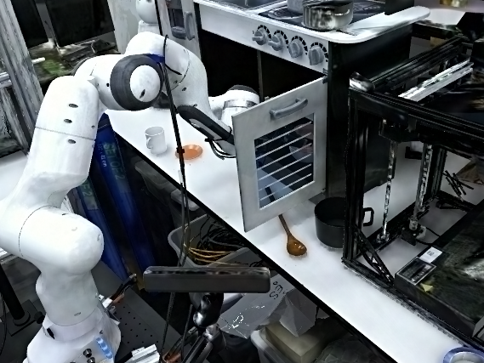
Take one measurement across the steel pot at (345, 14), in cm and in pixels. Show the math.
Actual size ≈ 11.3 cm
Edges: (302, 17), (352, 14)
Size in pixels = √((352 − 302)² + (17 − 14)²) = 50 px
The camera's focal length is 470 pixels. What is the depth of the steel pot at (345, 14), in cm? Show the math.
Distance = focal length × actual size / size in pixels = 470 × 11.3 / 50 = 106.2 cm
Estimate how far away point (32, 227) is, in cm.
83.1
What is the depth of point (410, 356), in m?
0.948
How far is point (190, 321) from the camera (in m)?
2.161
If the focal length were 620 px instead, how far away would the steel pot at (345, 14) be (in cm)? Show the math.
Distance = focal length × actual size / size in pixels = 620 × 11.3 / 50 = 140.1 cm
